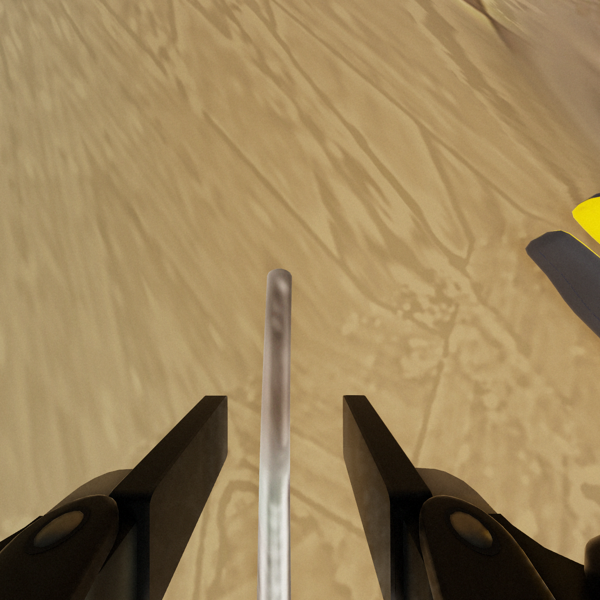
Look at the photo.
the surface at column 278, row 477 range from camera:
7.2 centimeters
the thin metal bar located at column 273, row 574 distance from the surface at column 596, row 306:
16.9 centimeters
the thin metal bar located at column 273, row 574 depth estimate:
6.7 centimeters
